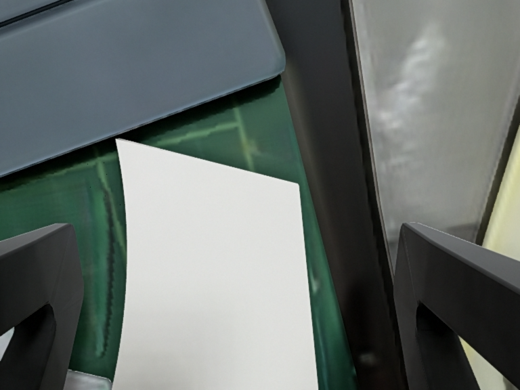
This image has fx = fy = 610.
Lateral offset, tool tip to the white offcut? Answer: 0.003 m left.
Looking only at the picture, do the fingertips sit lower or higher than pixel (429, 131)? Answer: Lower.
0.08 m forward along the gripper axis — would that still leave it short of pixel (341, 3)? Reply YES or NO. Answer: NO.
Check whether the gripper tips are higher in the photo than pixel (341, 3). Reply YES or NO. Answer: NO.
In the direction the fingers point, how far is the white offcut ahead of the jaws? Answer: ~0.007 m.
